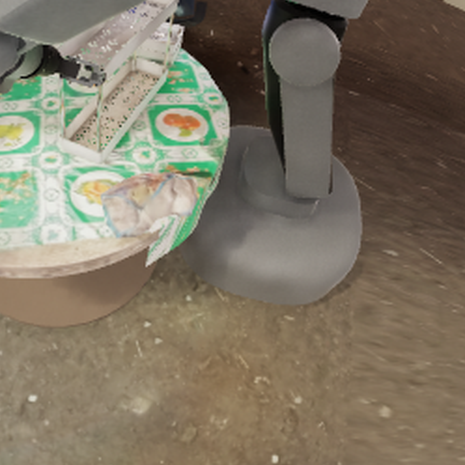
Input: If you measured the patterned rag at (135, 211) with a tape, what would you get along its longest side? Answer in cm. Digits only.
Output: 19.9
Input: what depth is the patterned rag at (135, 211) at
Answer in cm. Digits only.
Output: 81.8
